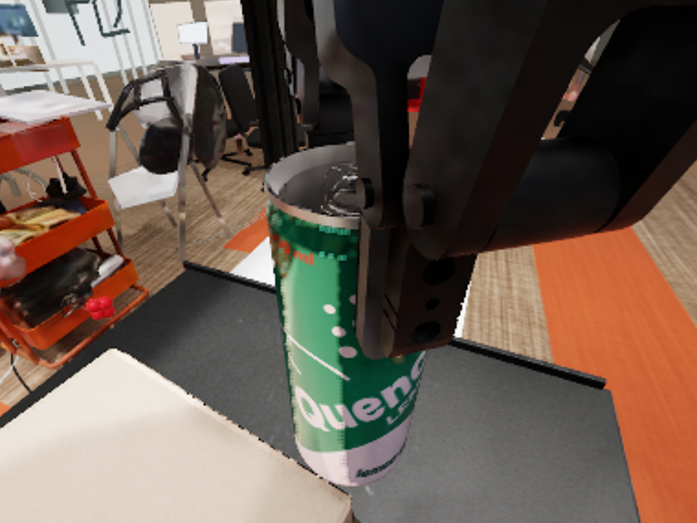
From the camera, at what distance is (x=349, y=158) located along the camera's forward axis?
0.113 m

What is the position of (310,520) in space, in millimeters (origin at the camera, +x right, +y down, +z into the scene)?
(-17, 112, 149)

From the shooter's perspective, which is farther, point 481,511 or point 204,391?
point 204,391

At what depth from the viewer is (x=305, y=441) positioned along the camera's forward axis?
0.136 m

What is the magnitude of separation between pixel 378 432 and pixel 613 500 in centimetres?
24.0

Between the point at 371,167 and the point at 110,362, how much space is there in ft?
0.804

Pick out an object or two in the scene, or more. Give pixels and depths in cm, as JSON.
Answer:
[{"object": "green can", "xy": [318, 226], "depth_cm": 7.5}]

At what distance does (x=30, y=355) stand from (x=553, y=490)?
1.373 m

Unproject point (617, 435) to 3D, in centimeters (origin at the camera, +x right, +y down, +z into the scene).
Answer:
(21.0, 13.7, 28.9)

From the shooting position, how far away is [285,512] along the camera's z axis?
0.151 m

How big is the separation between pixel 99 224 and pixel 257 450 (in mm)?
1217

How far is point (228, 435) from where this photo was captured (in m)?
0.179

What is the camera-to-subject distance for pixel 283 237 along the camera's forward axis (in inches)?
3.21

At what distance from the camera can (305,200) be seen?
8.6 cm

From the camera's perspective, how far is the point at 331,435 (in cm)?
12.1

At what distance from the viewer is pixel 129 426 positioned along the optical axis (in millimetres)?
183

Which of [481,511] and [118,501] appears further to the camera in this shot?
[481,511]

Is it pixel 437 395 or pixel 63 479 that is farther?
pixel 437 395
